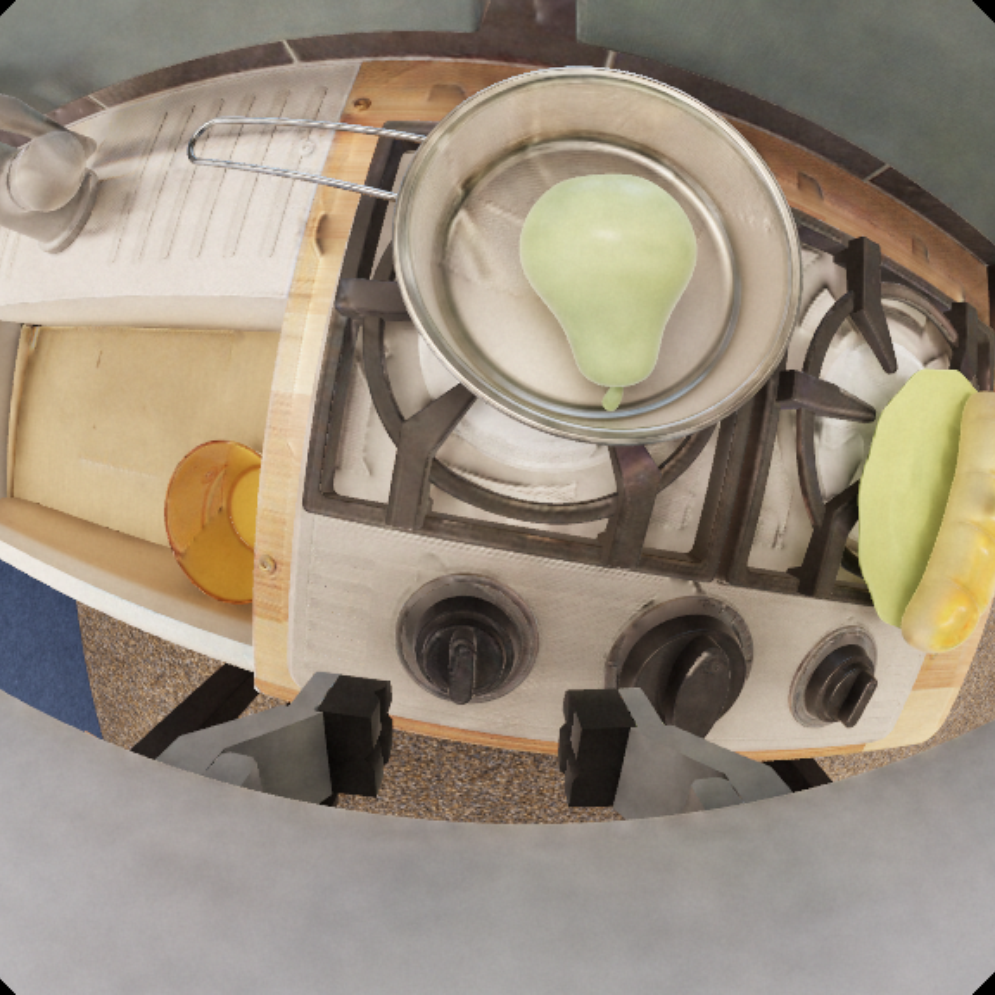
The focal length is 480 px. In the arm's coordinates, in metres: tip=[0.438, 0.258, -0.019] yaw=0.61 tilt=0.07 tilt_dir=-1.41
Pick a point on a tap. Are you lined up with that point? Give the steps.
Tap: at (61, 175)
Going straight down, the gripper lands at: (488, 602)
Gap right in the picture ≈ -0.182 m
Gap up in the picture ≈ 0.159 m
Picture right, in the arm's axes = (cos(yaw), sin(yaw)) = (cos(0.61), sin(0.61)) = (0.820, 0.573)
Picture up, in the arm's axes = (-sin(yaw), cos(yaw)) = (-0.573, 0.820)
Move = gap right · picture right + gap up · picture up = -0.182 · (0.820, 0.573) + 0.159 · (-0.573, 0.820) = (-0.240, 0.026) m
New position = tip + move = (0.438, 0.258) + (-0.240, 0.026) = (0.198, 0.284) m
Length of the move = √((-0.240)² + 0.026²) = 0.241 m
Lined up (within 0.02 m)? 0.241 ≥ 0.02, so no
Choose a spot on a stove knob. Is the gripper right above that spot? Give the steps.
Stove knob: at (484, 646)
Going straight down, the gripper lands at: (488, 602)
Gap right in the picture ≈ 0.000 m
Gap up in the picture ≈ -0.011 m
Picture right, in the arm's axes = (cos(yaw), sin(yaw)) = (cos(0.61), sin(0.61)) = (0.820, 0.573)
Picture up, in the arm's axes = (-sin(yaw), cos(yaw)) = (-0.573, 0.820)
Move = gap right · picture right + gap up · picture up = 0.000 · (0.820, 0.573) + (-0.011) · (-0.573, 0.820) = (0.006, -0.009) m
New position = tip + move = (0.438, 0.258) + (0.006, -0.009) = (0.444, 0.249) m
Length of the move = √(0.006² + (-0.009)²) = 0.011 m
Lined up (within 0.02 m)? 0.011 < 0.02, so yes
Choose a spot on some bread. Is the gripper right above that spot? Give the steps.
Bread: at (961, 591)
Going straight down, the gripper lands at: (488, 602)
Gap right in the picture ≈ 0.156 m
Gap up in the picture ≈ 0.019 m
Picture right, in the arm's axes = (cos(yaw), sin(yaw)) = (cos(0.61), sin(0.61)) = (0.820, 0.573)
Picture up, in the arm's axes = (-sin(yaw), cos(yaw)) = (-0.573, 0.820)
Move = gap right · picture right + gap up · picture up = 0.156 · (0.820, 0.573) + 0.019 · (-0.573, 0.820) = (0.117, 0.105) m
New position = tip + move = (0.438, 0.258) + (0.117, 0.105) = (0.555, 0.363) m
Length of the move = √(0.117² + 0.105²) = 0.157 m
Lined up (within 0.02 m)? 0.157 ≥ 0.02, so no
